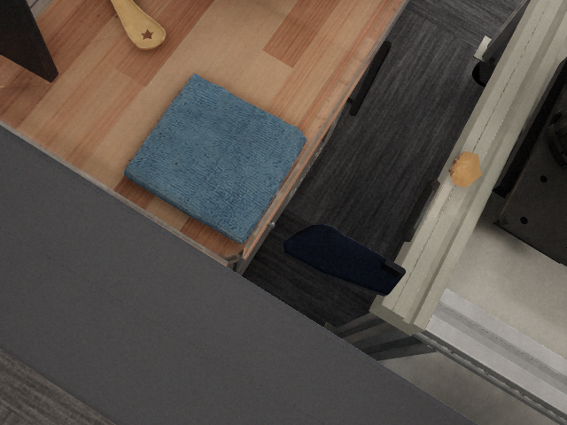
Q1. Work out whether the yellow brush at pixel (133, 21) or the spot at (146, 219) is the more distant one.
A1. The yellow brush at pixel (133, 21), by depth.

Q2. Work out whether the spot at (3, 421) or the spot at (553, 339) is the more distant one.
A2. The spot at (3, 421), by depth.

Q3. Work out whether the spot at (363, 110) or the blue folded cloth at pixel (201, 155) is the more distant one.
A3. The spot at (363, 110), by depth.

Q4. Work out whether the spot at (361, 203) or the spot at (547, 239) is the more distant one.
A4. The spot at (361, 203), by depth.

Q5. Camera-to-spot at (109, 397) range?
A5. The depth is 0.181 metres.

